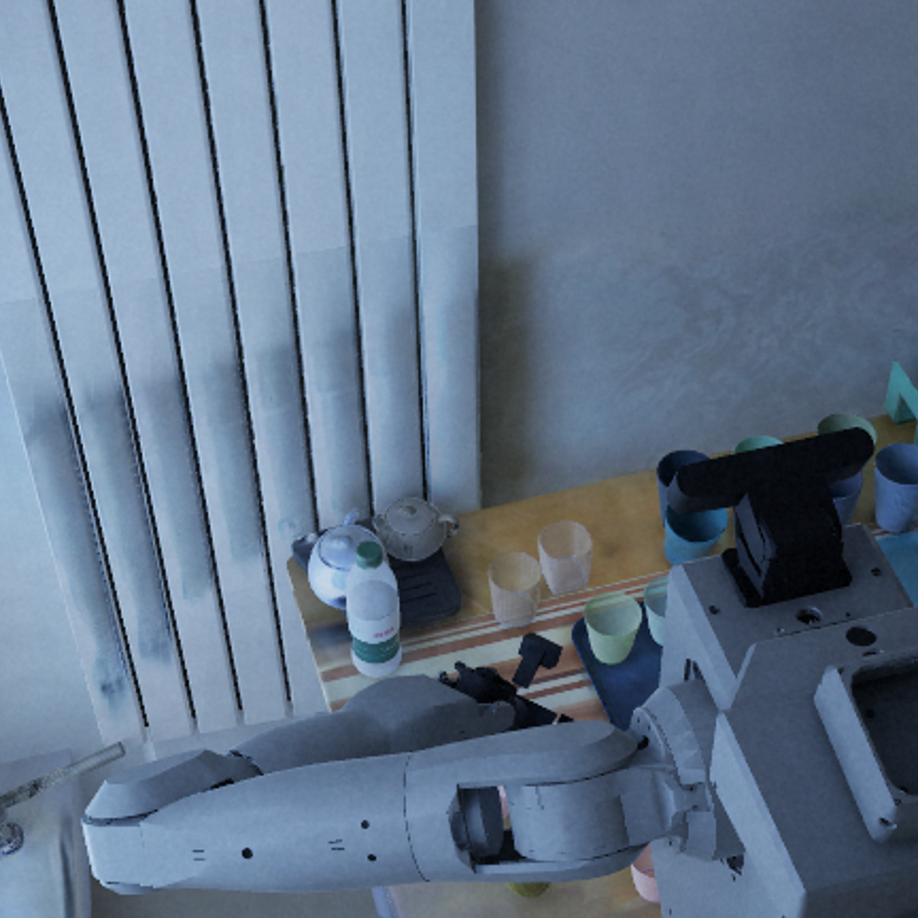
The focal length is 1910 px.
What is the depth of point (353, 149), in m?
2.21
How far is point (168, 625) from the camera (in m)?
2.76
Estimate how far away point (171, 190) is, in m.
2.20
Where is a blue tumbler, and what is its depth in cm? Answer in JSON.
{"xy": [910, 479], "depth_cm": 258.8}
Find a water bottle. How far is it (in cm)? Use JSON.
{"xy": [377, 610], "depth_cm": 237.5}
